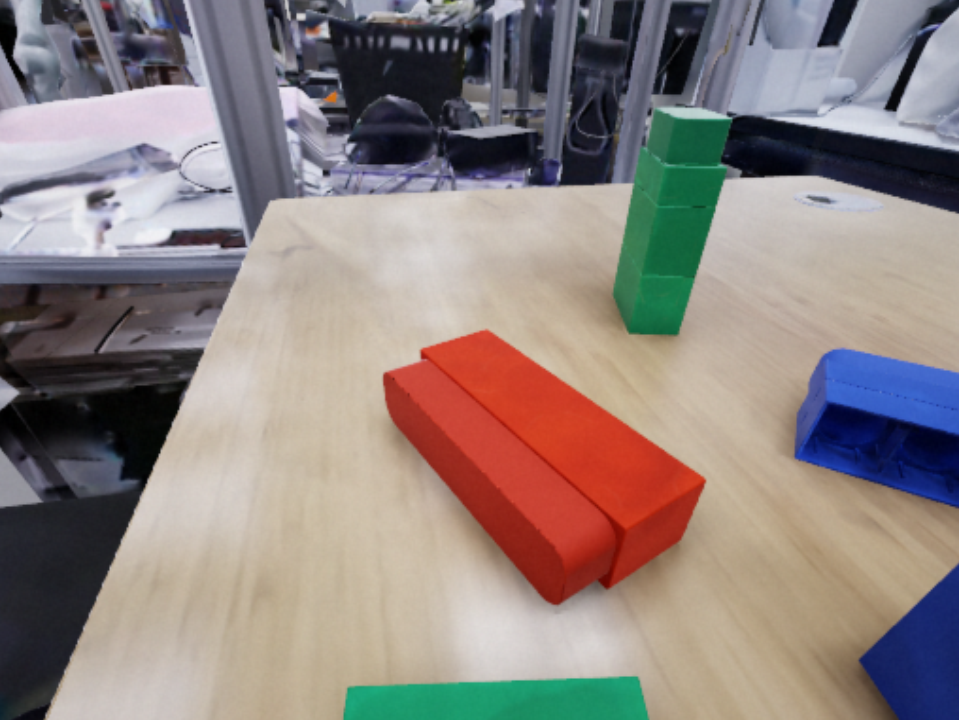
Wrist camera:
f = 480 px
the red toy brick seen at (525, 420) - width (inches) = 2.5
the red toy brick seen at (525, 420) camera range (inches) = 7.0
